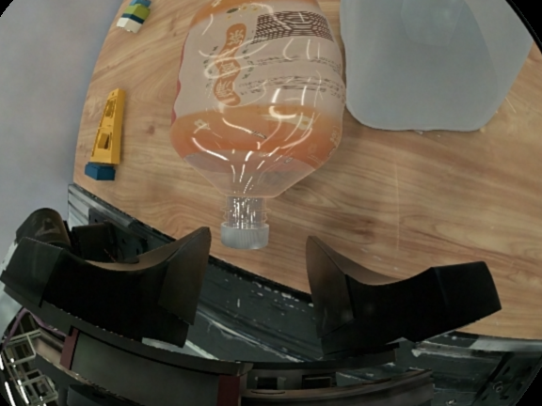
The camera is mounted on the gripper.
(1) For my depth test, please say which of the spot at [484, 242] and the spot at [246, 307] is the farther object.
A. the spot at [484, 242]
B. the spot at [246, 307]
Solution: B. the spot at [246, 307]
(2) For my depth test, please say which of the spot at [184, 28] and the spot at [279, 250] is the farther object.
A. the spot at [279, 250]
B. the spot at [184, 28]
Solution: B. the spot at [184, 28]
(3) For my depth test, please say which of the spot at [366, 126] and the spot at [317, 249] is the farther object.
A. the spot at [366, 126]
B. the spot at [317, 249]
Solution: A. the spot at [366, 126]
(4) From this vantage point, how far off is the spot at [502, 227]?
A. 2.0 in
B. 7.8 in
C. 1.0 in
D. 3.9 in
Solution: D. 3.9 in
